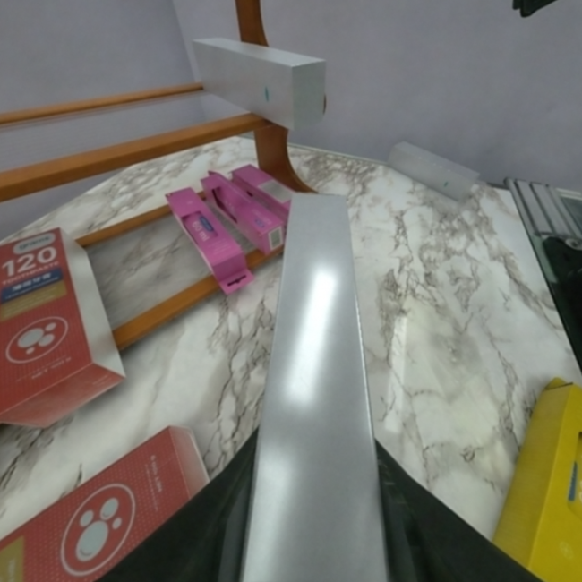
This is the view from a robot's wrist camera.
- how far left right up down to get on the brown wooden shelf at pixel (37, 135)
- Left: 22.5 centimetres, up: 12.2 centimetres
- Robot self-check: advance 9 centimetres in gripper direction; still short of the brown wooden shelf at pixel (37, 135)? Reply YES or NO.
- YES
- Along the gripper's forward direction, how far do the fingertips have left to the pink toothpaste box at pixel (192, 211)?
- 23.3 centimetres
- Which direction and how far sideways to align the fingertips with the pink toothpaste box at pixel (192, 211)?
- Left: 15.3 centimetres
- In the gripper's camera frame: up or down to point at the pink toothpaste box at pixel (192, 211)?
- Up
